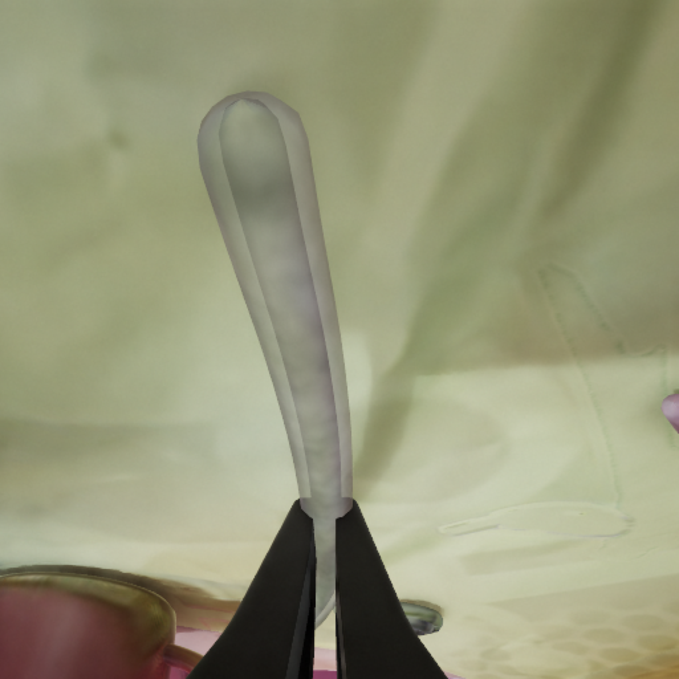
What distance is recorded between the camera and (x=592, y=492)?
0.168 m

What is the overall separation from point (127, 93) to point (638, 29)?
63 millimetres

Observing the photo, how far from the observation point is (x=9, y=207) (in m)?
0.093

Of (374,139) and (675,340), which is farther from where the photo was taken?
(675,340)

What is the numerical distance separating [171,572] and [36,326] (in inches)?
5.88

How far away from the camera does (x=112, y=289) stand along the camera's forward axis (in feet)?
0.352

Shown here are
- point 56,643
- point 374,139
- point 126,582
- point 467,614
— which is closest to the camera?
point 374,139

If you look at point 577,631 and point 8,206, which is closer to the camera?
point 8,206

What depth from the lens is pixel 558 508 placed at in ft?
0.581

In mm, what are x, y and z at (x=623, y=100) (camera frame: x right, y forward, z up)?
(37, 77, 31)

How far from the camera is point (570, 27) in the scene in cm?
7.0

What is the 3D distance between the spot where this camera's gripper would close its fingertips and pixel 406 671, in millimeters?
45

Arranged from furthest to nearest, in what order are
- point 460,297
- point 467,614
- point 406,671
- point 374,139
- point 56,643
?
point 467,614 → point 56,643 → point 460,297 → point 374,139 → point 406,671

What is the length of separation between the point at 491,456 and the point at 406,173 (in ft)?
0.298

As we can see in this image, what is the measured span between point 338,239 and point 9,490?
0.139m

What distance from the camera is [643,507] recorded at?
0.574 ft

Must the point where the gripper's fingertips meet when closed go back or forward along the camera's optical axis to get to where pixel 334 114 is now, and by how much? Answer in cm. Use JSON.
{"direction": "back", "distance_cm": 2.5}

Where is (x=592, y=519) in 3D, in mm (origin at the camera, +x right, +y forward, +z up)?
(77, 183, -55)

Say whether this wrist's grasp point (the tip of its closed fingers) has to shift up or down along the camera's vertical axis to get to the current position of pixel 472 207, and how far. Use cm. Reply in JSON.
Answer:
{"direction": "up", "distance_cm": 5.2}

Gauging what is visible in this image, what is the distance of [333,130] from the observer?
0.081 metres

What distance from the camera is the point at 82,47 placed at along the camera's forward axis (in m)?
0.073

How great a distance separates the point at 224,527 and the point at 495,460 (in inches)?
3.64

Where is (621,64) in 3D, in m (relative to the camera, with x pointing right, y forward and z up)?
(0.035, 0.073, 0.034)

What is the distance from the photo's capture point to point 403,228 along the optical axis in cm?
9.5

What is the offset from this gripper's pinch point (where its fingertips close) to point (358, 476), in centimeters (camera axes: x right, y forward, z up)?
(0.8, 5.9, -0.6)

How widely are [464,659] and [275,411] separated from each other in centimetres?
27.1

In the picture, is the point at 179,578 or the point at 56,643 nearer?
the point at 56,643
